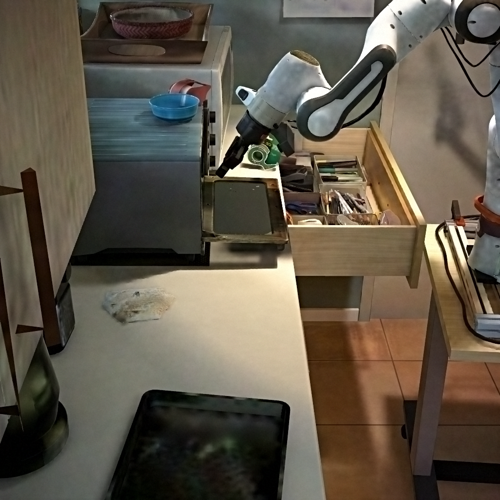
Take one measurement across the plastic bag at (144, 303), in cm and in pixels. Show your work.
Real span ≈ 13.9 cm
Edges: (106, 309), (174, 299)
Span in the image = √((174 - 106)² + (309 - 299)²) = 69 px
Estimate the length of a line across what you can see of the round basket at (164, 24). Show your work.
Real span ≈ 23.5 cm
Edges: (112, 22), (192, 22)
Span in the image = 192 - 112 = 80 px
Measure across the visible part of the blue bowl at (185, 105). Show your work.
Real span ≈ 10.7 cm
Edges: (151, 107), (197, 107)
Span in the image = 197 - 151 = 46 px
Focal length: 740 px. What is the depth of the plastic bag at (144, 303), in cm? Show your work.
Distance from the camera = focal length × real span / span in the image = 740 × 13.9 / 69 = 149.1 cm
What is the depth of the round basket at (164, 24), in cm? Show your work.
Distance from the camera = focal length × real span / span in the image = 740 × 23.5 / 80 = 217.4 cm
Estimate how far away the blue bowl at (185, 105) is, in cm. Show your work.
Distance from the camera = focal length × real span / span in the image = 740 × 10.7 / 46 = 172.1 cm
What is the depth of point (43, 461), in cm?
111.4
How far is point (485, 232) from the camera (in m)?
1.813
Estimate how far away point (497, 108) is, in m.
1.665
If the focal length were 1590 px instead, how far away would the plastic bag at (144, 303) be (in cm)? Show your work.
Distance from the camera = focal length × real span / span in the image = 1590 × 13.9 / 69 = 320.3 cm
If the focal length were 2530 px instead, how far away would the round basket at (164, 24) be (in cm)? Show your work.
Distance from the camera = focal length × real span / span in the image = 2530 × 23.5 / 80 = 743.2 cm
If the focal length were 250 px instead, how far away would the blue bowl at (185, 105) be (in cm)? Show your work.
Distance from the camera = focal length × real span / span in the image = 250 × 10.7 / 46 = 58.2 cm
